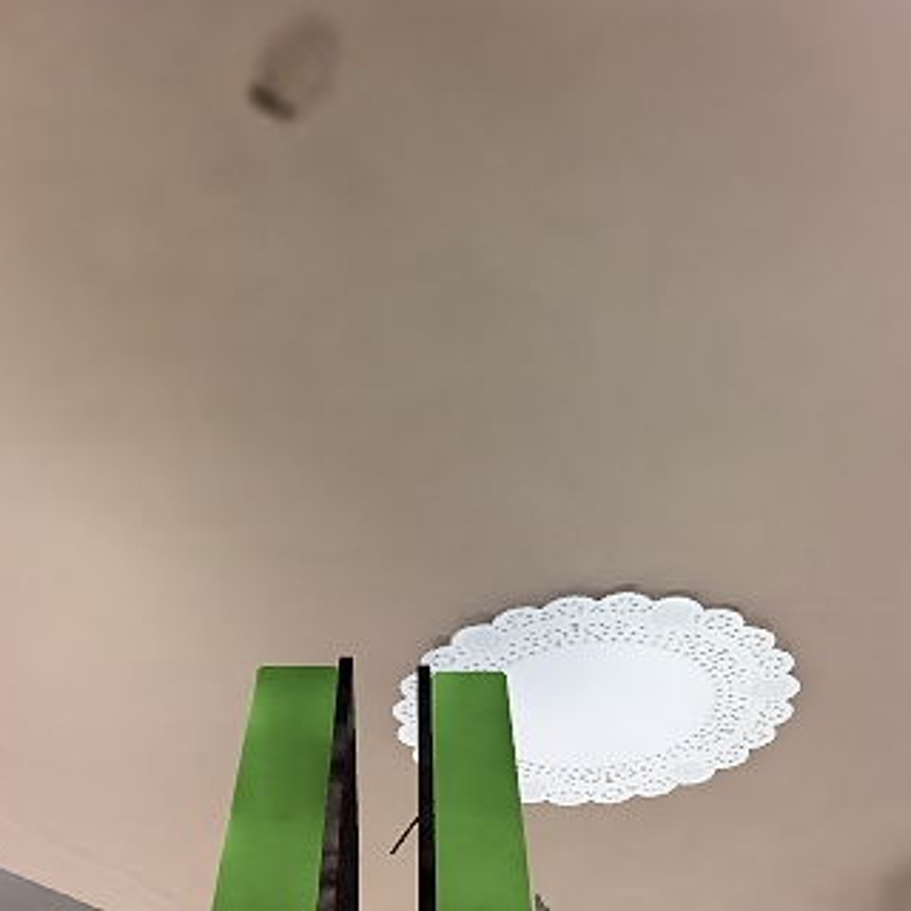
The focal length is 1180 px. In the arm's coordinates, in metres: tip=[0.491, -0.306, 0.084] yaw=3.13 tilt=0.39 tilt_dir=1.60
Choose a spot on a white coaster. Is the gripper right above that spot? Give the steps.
White coaster: at (641, 704)
Spot straight below the gripper: (390, 128)
Offset right in the image: about 0.059 m
Offset up in the image: about -0.159 m
Image right, in the arm's axes = (cos(yaw), sin(yaw)) = (cos(3.13), sin(3.13)) = (-1.000, 0.012)
Image up, in the arm's axes = (-sin(yaw), cos(yaw)) = (-0.012, -1.000)
Move = offset right * image right + offset up * image up = 0.059 * (-1.000, 0.012) + (-0.159) * (-0.012, -1.000) = (-0.057, 0.160) m
New position = tip + move = (0.491, -0.306) + (-0.057, 0.160) = (0.434, -0.146) m
Length of the move = sqrt((-0.057)^2 + 0.160^2) = 0.170 m
Lined up (within 0.02 m)? 0.170 >= 0.02, so no
